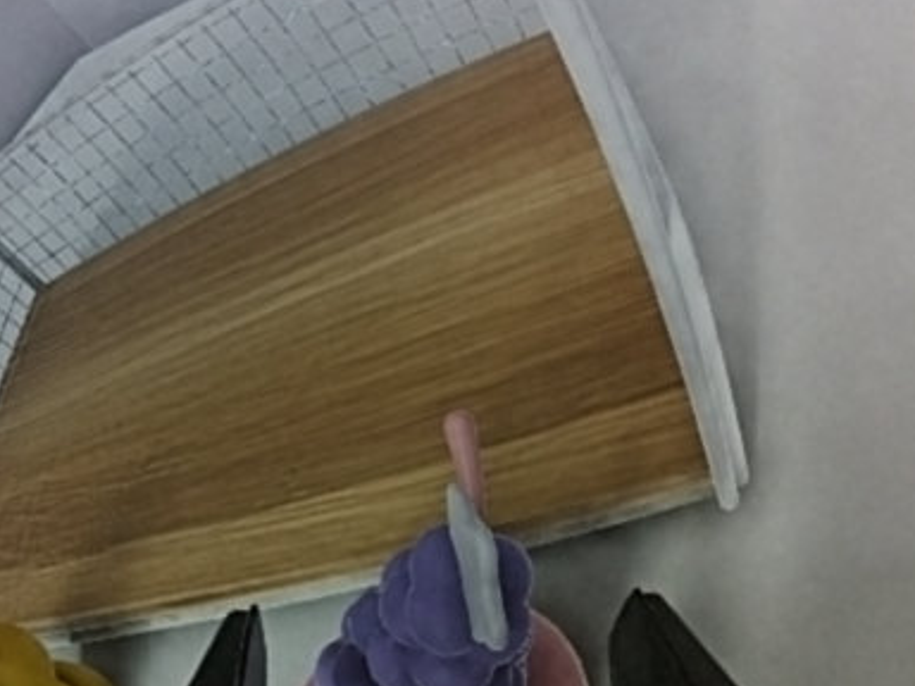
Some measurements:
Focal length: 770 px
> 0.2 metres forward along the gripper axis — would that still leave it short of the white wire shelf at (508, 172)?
no
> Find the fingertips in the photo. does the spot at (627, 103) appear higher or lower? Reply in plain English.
The spot at (627, 103) is higher in the photo.
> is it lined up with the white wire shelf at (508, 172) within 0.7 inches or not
no
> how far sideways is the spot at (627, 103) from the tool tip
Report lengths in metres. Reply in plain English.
The lateral shift required before the jaws line up with the spot at (627, 103) is 0.030 metres to the right.
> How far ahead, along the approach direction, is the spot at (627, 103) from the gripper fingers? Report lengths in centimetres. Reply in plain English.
Projected onto the approach axis, the distance from the fingertips to the spot at (627, 103) comes to 5.1 centimetres.
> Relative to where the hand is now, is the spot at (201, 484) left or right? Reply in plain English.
In this image, the spot at (201, 484) sits on the gripper's left.
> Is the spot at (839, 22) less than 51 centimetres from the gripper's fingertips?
yes
